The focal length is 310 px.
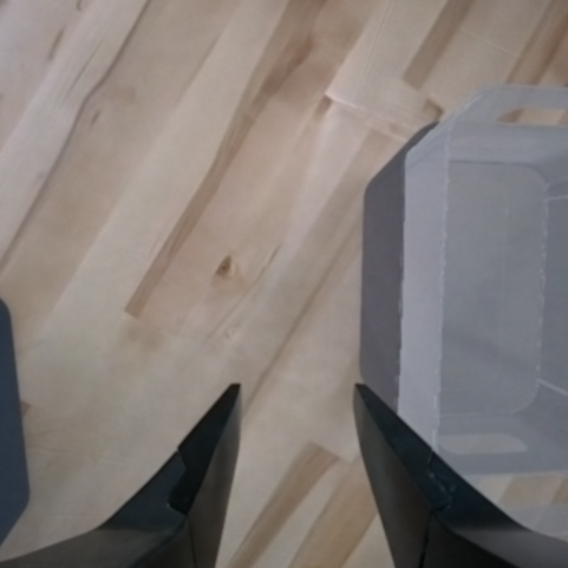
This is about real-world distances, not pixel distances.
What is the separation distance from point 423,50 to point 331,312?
0.719 feet

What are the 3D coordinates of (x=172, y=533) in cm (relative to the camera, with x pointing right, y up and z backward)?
(-2.0, -4.5, -6.2)

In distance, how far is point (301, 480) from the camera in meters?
0.271

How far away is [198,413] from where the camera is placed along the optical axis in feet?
0.838

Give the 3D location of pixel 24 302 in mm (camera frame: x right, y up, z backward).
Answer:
(-192, -13, -231)

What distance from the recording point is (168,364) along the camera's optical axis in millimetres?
248

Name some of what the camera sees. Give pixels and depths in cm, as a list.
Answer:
- grey basket [376,214]: 20.8 cm

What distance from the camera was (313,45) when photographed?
8.79 inches

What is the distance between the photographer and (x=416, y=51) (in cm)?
23.1

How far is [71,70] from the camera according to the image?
0.211m

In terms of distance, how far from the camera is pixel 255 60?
0.221 metres

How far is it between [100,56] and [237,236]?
0.163 meters

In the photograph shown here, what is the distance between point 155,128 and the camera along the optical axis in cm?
22.2

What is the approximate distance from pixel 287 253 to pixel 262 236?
0.92 inches

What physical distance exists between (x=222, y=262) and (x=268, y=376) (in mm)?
97

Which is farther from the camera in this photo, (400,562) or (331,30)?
(331,30)

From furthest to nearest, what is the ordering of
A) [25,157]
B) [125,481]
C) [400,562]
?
[125,481] → [25,157] → [400,562]
